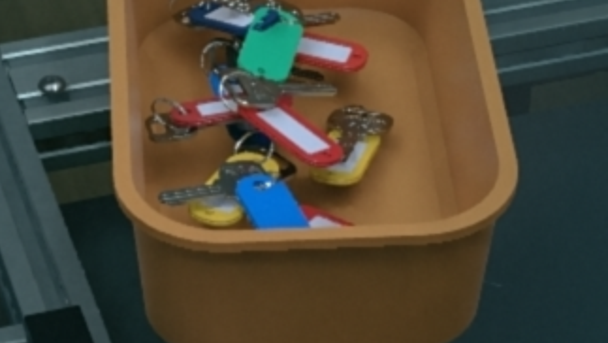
point (144, 334) depth estimate: 104.3 centimetres
the orange tray seen at (255, 61) distance from lens: 103.2 centimetres
d(point (405, 123), the orange tray seen at (255, 61)): 7.7 centimetres
true distance point (144, 334) to point (234, 249): 15.7 centimetres
greater camera distance (point (140, 112), point (234, 249)): point (140, 112)
